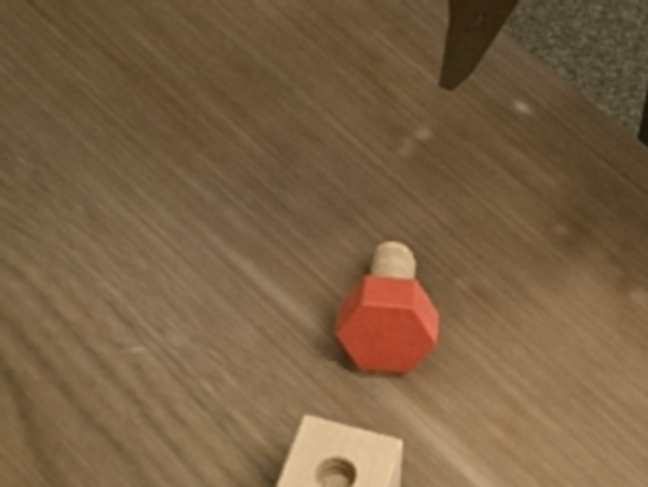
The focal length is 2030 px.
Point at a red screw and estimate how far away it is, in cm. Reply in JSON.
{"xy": [372, 326], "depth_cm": 53.9}
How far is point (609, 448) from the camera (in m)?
0.55
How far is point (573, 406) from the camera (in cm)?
55.3
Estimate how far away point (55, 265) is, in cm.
56.4
